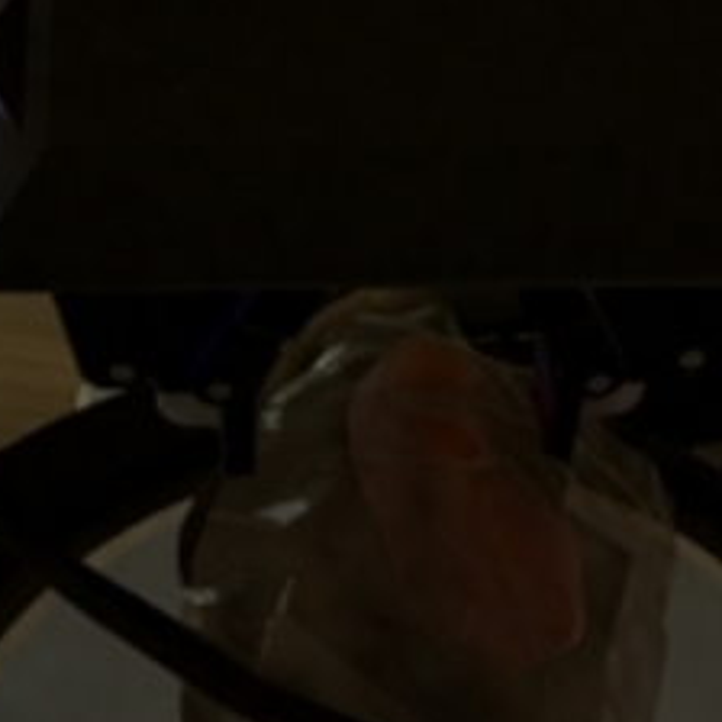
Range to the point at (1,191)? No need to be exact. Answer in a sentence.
From the viewpoint of this photo, the point at (1,191) is 17 centimetres away.
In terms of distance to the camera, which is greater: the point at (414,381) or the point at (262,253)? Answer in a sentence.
Of the point at (414,381) and the point at (262,253), the more remote from the camera is the point at (414,381).
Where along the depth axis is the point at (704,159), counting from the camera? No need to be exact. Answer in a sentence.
The point at (704,159) lies at roughly 17 centimetres from the camera.
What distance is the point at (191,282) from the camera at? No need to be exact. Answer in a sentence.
The photo places the point at (191,282) at a depth of 17 centimetres.
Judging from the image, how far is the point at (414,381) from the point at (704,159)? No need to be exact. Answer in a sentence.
Going straight from the point at (414,381) to the point at (704,159) covers 19 centimetres.
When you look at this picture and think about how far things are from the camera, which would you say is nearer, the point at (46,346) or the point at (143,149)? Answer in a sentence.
Between the point at (143,149) and the point at (46,346), the nearer to the camera turns out to be the point at (143,149).
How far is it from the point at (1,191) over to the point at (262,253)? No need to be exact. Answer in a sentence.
The point at (1,191) and the point at (262,253) are 3 centimetres apart.
